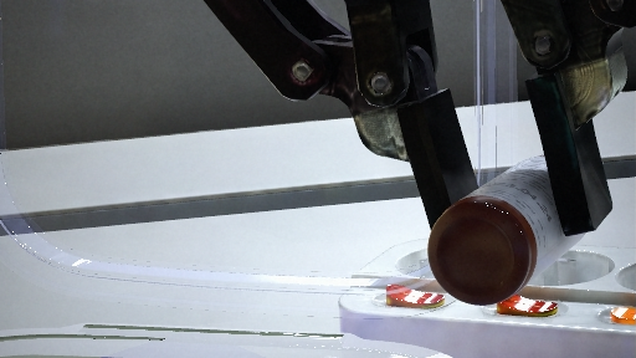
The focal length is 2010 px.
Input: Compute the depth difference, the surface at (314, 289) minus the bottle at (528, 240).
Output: 0.160 meters
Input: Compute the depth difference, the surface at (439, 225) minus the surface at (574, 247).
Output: -0.296 meters
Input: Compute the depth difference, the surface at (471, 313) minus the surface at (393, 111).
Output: 0.219 meters
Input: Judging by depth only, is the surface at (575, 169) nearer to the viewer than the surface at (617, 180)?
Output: yes
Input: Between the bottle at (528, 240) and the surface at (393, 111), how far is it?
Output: 0.053 meters
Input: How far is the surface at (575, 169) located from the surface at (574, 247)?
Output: 0.285 meters
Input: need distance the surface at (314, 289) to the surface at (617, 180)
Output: 0.390 meters
